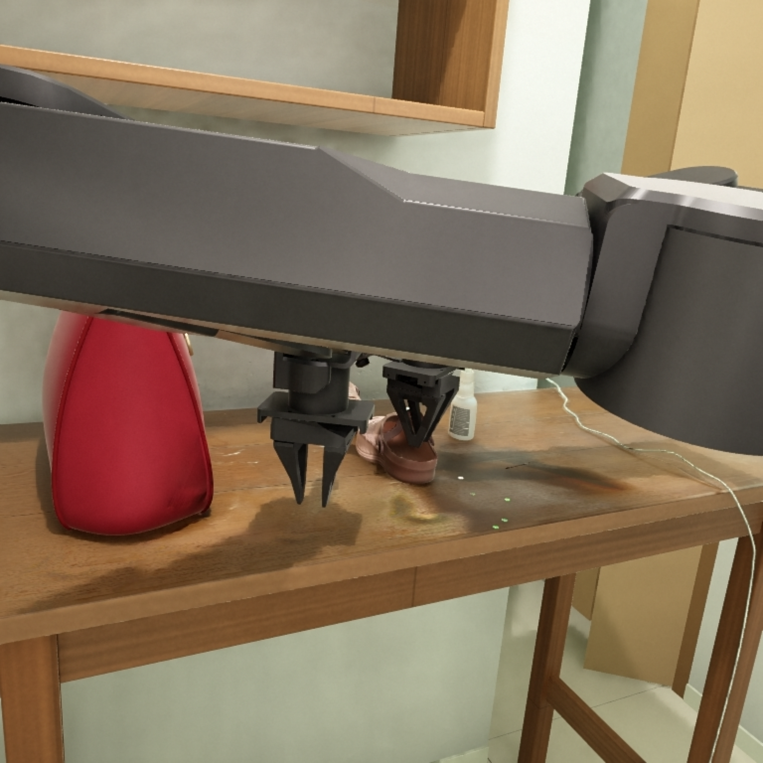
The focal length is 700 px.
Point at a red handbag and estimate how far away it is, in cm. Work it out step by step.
Position in the image: (140, 422)
Edge pixels: (43, 428), (202, 409)
Span in pixels = √((202 - 43)² + (428 - 409)²) = 160 px
Physical span ≈ 15.0 cm
Distance = focal length · physical span / span in pixels = 700 · 15.0 / 160 = 65.6 cm
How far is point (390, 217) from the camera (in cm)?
30.9
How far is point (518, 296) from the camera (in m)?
0.306
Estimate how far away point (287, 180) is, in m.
0.311
